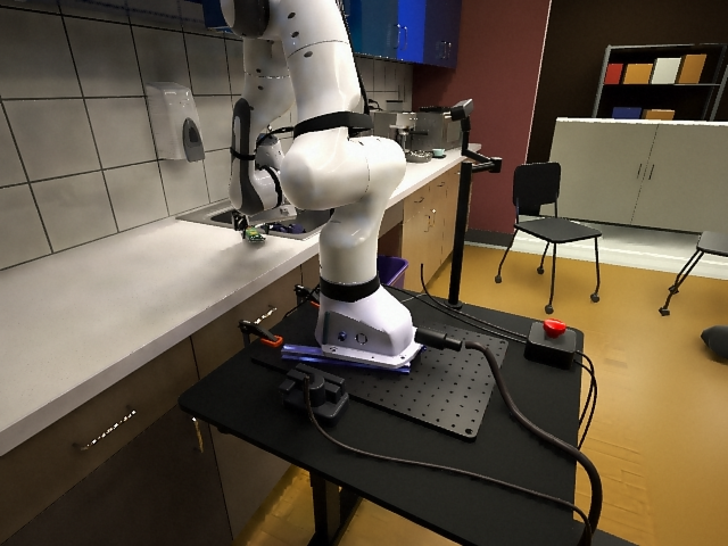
Q1. What's the distance to the spot at pixel (654, 383) from the camera position, in centimeters?
A1. 196.0 cm.

Q2. farther from camera: the low cabinet door at (430, 266) or the spot at pixel (9, 98)?
A2. The low cabinet door at (430, 266).

Q3. how far away is the spot at pixel (300, 191) from the camera in this shot
Give it in centimeters.
A3. 62.9 cm.

Q4. what is distance of the cupboard door at (427, 51) to the camera
Give it in centimeters.
A4. 257.8 cm.

